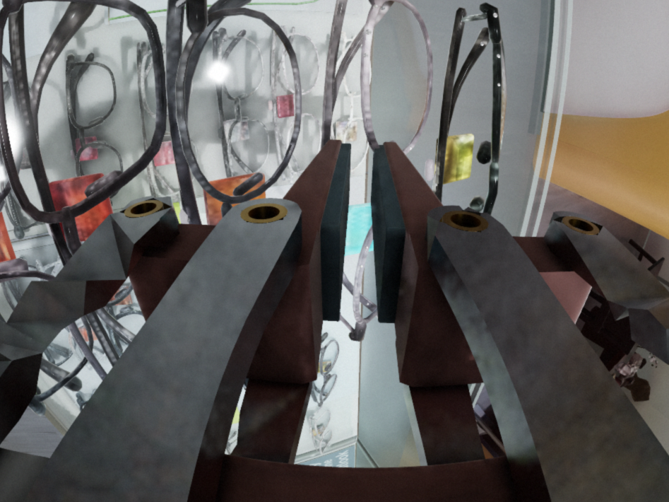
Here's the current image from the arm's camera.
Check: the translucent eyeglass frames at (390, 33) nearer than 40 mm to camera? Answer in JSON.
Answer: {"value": false}
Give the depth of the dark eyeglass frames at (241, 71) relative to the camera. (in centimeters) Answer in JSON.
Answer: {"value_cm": 8.0}
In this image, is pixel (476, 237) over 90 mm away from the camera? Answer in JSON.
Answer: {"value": false}
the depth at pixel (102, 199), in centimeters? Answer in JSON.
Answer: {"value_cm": 8.4}
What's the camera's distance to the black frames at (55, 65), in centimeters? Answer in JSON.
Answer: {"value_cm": 5.9}
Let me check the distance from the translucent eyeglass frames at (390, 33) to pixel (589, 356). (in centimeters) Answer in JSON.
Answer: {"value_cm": 9.6}
